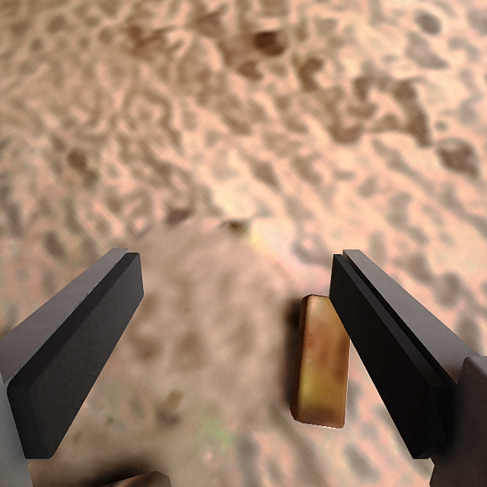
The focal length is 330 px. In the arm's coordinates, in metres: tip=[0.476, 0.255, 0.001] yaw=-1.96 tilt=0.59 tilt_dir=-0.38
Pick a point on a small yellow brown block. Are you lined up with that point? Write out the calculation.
Small yellow brown block: at (319, 396)
Where the gripper would land: (237, 300)
Offset right in the image ≈ 0.035 m
Offset up in the image ≈ -0.040 m
Image right, in the arm's axes = (cos(yaw), sin(yaw)) = (cos(-1.96), sin(-1.96)) = (-0.379, -0.925)
Image up, in the arm's axes = (-sin(yaw), cos(yaw)) = (0.925, -0.379)
Move = offset right · image right + offset up · image up = 0.035 · (-0.379, -0.925) + (-0.040) · (0.925, -0.379) = (-0.050, -0.017) m
Target = tip + move = (0.476, 0.255) + (-0.050, -0.017) = (0.426, 0.238) m
Distance to move = √((-0.050)² + (-0.017)²) = 0.053 m
Lined up (within 0.02 m)? 0.053 ≥ 0.02, so no
